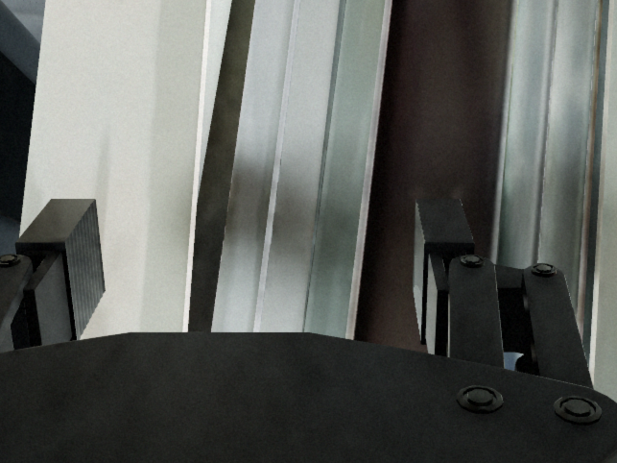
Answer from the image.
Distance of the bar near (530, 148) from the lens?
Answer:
around 222 mm
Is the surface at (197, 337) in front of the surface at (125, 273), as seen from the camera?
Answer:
yep
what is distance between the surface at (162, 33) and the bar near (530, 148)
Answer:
around 91 mm
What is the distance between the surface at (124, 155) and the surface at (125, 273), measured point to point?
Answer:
around 27 mm
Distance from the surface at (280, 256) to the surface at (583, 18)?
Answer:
around 96 mm
